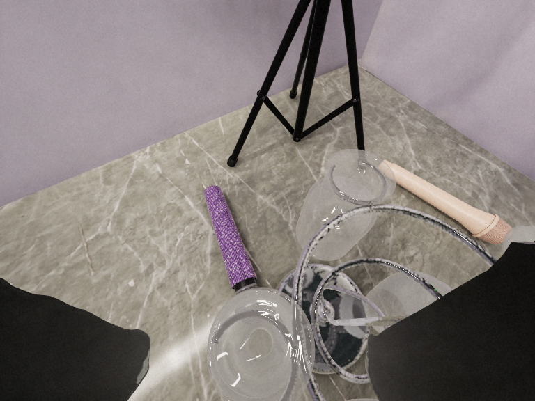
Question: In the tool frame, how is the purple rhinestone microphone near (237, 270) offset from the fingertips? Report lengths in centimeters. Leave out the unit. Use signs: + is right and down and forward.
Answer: (-3.9, +5.1, +23.8)

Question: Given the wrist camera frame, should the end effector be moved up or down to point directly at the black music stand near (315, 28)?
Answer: up

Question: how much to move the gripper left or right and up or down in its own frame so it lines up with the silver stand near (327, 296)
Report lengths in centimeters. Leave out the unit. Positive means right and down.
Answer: (+9.3, +9.2)

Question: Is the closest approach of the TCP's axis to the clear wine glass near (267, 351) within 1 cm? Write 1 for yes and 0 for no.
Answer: 0

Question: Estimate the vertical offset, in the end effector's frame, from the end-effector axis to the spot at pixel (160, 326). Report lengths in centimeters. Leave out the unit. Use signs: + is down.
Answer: +13.2

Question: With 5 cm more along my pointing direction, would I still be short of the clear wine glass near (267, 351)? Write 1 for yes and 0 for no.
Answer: 0

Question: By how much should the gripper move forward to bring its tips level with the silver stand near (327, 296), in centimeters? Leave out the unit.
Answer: 24.3

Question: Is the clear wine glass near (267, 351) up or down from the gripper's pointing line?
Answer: down

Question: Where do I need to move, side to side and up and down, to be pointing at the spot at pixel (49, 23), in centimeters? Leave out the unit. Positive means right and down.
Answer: (-28.0, -28.3)

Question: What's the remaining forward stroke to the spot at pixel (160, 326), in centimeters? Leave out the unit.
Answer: 23.7

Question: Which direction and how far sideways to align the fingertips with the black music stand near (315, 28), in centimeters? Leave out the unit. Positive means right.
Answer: +7.4

